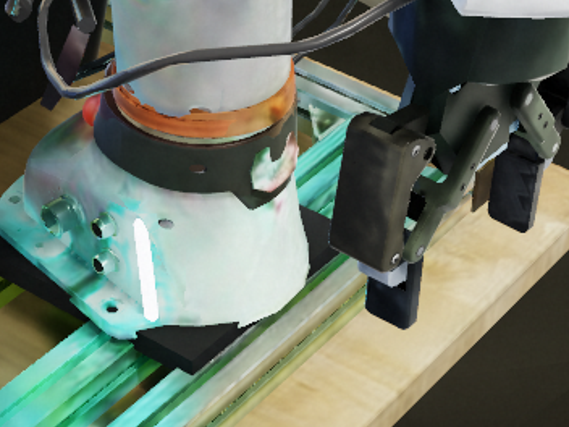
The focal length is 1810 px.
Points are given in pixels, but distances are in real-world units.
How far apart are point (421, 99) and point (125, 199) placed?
19.04 inches

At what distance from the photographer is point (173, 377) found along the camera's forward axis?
1166 mm

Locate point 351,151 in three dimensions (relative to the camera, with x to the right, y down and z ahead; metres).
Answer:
(0.025, -0.023, 0.686)

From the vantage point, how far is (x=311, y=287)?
1256 mm

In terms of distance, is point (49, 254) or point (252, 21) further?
point (49, 254)

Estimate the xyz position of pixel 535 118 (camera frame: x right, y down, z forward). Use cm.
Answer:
(10.3, -3.9, 74.4)

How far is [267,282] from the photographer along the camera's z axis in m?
1.193

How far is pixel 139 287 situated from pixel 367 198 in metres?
0.513

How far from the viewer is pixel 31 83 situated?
138.6 centimetres

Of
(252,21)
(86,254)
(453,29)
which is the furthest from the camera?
(86,254)

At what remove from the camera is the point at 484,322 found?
1.295 metres

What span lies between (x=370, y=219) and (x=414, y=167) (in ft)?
0.088

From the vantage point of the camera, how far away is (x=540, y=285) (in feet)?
7.900

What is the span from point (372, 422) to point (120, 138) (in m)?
0.253

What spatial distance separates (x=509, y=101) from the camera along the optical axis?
2.393 feet

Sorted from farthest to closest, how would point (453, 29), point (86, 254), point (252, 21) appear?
point (86, 254), point (252, 21), point (453, 29)

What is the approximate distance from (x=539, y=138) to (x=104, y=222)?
1.541 ft

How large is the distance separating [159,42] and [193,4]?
0.043m

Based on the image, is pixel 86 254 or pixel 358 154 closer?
pixel 358 154

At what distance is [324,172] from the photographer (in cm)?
134.3

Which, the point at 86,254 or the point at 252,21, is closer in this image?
the point at 252,21

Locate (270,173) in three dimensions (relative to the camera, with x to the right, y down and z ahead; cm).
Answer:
(-0.9, -2.5, 114.4)

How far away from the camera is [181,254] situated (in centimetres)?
115.8
